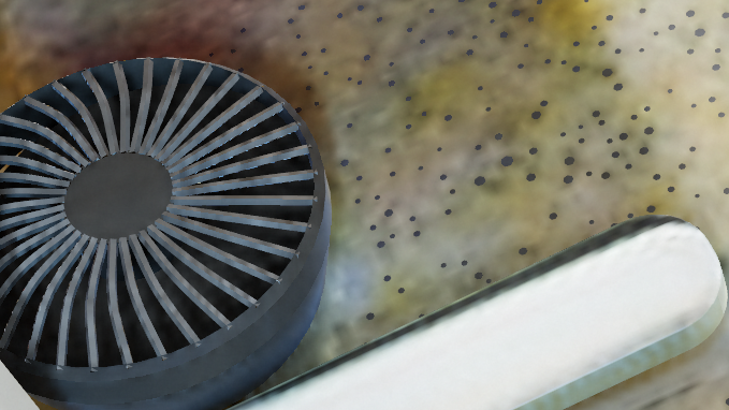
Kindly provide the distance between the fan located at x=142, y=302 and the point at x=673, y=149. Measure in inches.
The estimated distance from the point at x=673, y=149 to the fan located at x=142, y=302 is 11.2 inches.

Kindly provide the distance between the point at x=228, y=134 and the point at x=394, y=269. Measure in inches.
The estimated distance from the point at x=394, y=269 to the point at x=228, y=134 is 4.4 inches.

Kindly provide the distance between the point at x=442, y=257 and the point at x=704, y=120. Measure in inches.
The estimated distance from the point at x=704, y=120 to the point at x=442, y=257 is 6.0 inches.

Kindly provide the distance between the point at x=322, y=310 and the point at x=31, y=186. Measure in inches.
The estimated distance from the point at x=31, y=186 to the point at x=322, y=310 is 6.8 inches.

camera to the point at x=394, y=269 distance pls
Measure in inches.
In camera coordinates, the point at x=394, y=269 has a depth of 45.6 inches.

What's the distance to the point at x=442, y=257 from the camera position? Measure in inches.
In camera coordinates, the point at x=442, y=257 has a depth of 45.4 inches.

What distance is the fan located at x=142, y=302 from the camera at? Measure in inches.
Relative to the camera, the fan located at x=142, y=302 sits at a depth of 44.2 inches.

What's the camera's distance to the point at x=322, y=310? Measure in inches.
From the lens, the point at x=322, y=310 is about 45.5 inches away.

